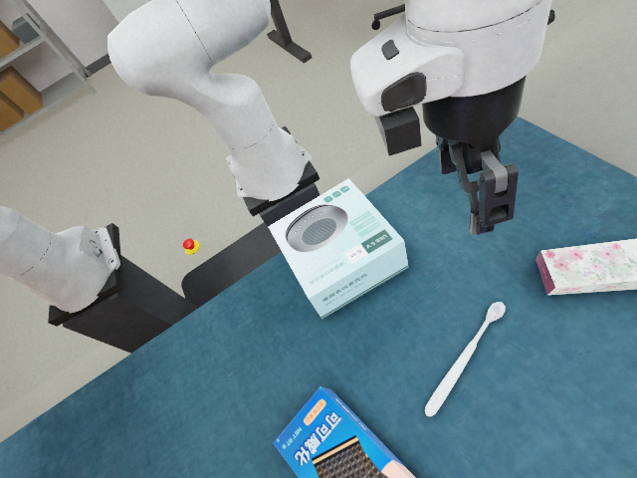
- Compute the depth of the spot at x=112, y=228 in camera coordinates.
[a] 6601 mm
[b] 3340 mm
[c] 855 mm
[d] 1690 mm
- [c] 855 mm
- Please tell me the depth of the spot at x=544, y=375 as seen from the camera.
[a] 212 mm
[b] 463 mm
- [b] 463 mm
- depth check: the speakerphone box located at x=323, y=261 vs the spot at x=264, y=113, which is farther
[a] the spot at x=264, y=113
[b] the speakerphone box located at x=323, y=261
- [a] the spot at x=264, y=113
